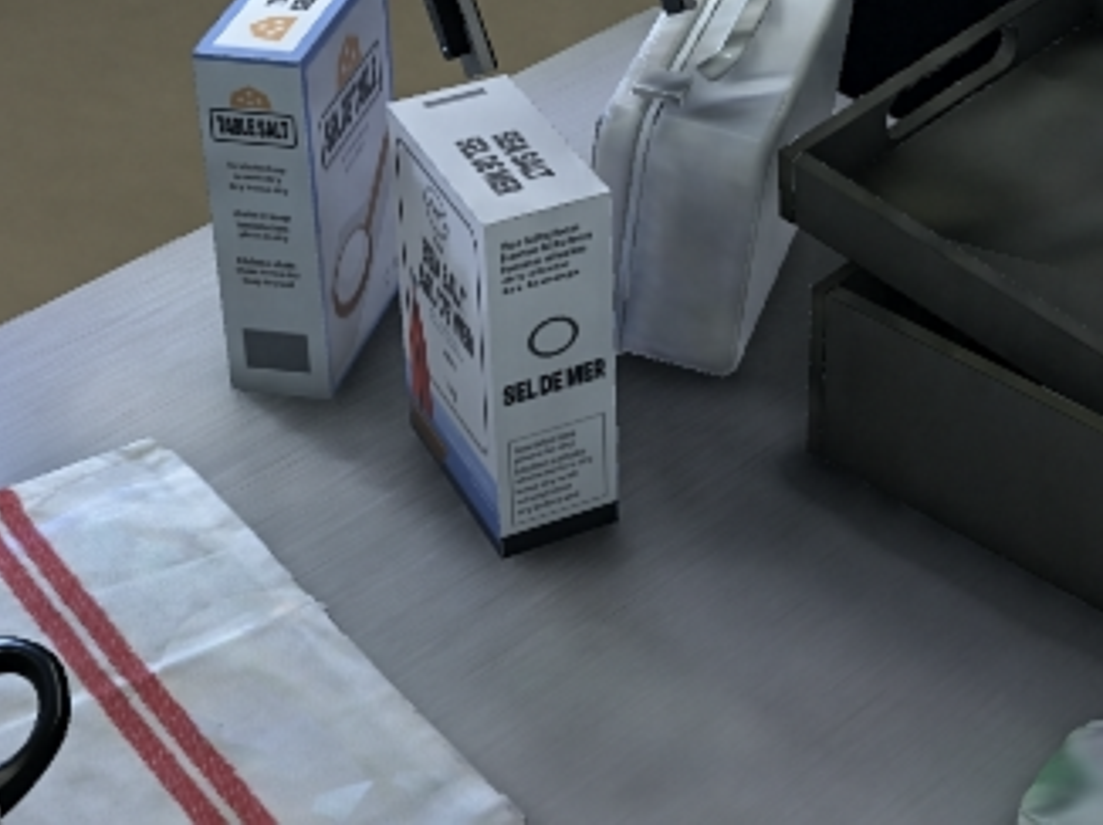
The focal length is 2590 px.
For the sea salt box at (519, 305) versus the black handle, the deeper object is the sea salt box.
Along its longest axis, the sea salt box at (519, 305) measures 188 millimetres.
